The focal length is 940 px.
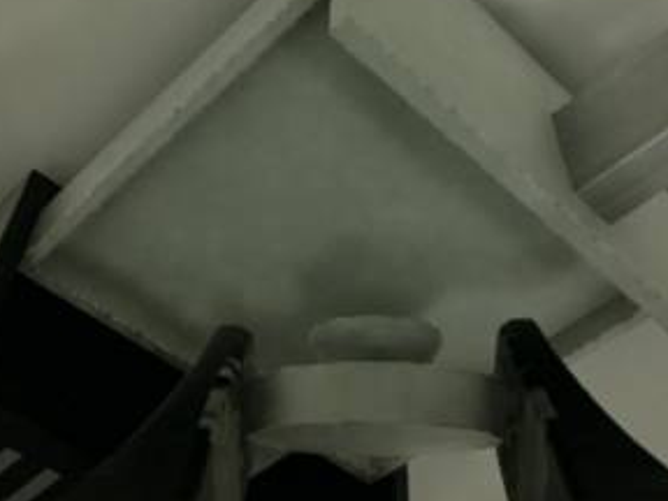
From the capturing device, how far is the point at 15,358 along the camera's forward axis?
221mm

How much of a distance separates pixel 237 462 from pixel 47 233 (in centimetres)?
5.9

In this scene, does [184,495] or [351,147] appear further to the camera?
[351,147]

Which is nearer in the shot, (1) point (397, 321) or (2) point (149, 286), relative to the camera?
(1) point (397, 321)

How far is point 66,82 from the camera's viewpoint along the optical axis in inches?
7.07

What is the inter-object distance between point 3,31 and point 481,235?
0.322 feet

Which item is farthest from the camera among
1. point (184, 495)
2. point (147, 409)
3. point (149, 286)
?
point (147, 409)

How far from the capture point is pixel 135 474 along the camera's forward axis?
0.119 m

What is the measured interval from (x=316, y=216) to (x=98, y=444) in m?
0.057

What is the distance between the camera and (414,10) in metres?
0.132

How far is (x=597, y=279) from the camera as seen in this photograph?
0.192 m

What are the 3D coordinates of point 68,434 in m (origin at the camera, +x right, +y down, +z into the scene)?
(-0.045, 0.031, 0.162)

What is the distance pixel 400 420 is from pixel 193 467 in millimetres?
33

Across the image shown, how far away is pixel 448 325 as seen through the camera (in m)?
0.201

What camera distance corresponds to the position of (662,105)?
0.440ft

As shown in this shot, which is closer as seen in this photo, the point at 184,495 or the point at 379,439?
the point at 184,495

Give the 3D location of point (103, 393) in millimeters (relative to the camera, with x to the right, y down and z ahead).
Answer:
(-55, 34, 229)

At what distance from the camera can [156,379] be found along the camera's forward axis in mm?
225

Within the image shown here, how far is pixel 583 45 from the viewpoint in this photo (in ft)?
0.564

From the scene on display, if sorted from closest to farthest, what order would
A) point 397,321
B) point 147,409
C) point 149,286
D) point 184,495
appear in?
point 184,495
point 397,321
point 149,286
point 147,409

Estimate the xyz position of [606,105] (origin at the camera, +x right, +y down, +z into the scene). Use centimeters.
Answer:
(4.2, -2.3, 14.4)

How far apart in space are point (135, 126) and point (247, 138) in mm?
21

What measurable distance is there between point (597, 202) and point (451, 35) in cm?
3.3
